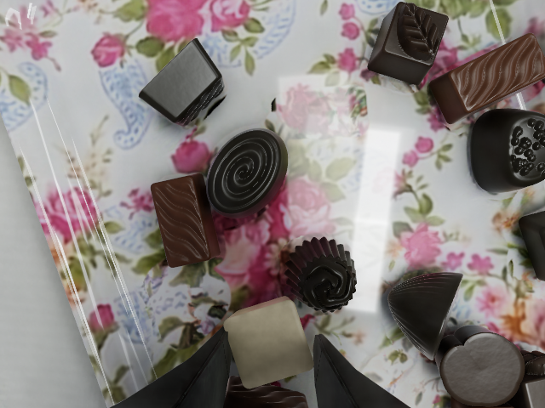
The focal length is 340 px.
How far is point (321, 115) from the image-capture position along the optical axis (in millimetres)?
139

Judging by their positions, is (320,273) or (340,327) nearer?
(320,273)

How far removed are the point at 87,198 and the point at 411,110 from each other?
136mm

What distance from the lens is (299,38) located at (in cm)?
13.7

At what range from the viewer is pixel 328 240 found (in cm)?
14.1

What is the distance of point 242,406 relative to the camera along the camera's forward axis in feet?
0.41

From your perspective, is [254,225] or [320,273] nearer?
[320,273]

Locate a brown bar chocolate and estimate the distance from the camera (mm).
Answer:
[497,65], 122 mm

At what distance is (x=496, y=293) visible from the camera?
5.54 inches

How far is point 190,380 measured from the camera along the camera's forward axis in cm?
8.3

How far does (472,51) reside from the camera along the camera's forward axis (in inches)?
5.38

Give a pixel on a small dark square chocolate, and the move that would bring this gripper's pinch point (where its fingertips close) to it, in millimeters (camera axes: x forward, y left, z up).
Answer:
(402, 40), offset (-12, -46, 104)

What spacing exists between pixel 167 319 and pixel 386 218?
10.0 centimetres

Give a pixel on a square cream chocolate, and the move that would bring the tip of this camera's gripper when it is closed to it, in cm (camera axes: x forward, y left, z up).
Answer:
(268, 335), offset (-0.6, 0.1, -0.1)

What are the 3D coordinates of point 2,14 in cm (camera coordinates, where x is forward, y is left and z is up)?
(13.2, 10.4, 7.3)

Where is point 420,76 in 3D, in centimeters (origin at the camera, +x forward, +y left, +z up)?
(12.9, -5.6, 4.8)

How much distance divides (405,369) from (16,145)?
17.7 cm

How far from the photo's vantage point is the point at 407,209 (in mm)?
140

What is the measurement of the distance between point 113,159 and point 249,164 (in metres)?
0.06

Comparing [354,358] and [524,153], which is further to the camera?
[354,358]
